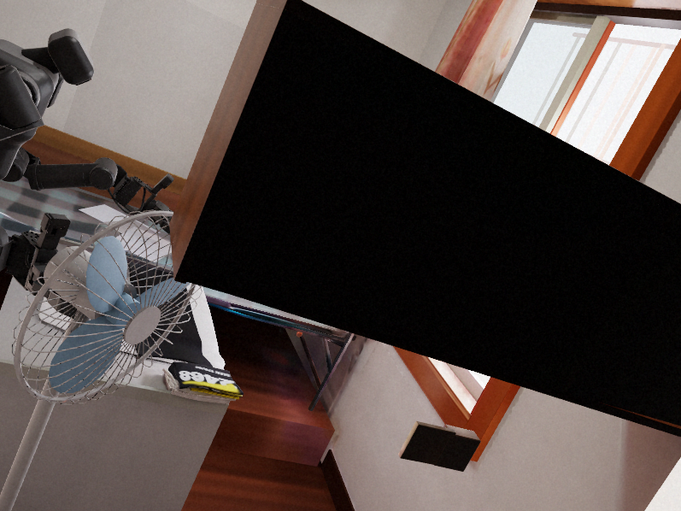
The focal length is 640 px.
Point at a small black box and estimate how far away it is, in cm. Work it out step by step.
Location: (450, 449)
Endpoints: (435, 465), (444, 424)
Apparent span = √((444 − 435)² + (465 − 424)²) = 42 px
Physical span ≈ 7.8 cm
Distance = focal length × physical span ÷ apparent span = 640 × 7.8 ÷ 42 = 118.9 cm
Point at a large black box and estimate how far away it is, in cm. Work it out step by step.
Location: (598, 279)
Endpoints: (441, 361), (534, 124)
Apparent span = √((534 − 441)² + (361 − 124)²) = 255 px
Physical span ≈ 42.9 cm
Distance = focal length × physical span ÷ apparent span = 640 × 42.9 ÷ 255 = 107.7 cm
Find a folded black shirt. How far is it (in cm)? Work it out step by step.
Location: (219, 378)
Endpoints: (170, 373), (235, 382)
Apparent span = √((235 − 170)² + (382 − 373)²) = 66 px
Physical span ≈ 16.9 cm
Distance = focal length × physical span ÷ apparent span = 640 × 16.9 ÷ 66 = 163.9 cm
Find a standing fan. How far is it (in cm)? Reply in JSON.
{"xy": [101, 337], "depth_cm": 120.0}
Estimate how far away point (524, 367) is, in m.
1.200
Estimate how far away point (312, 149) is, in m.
0.902
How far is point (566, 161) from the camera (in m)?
1.046
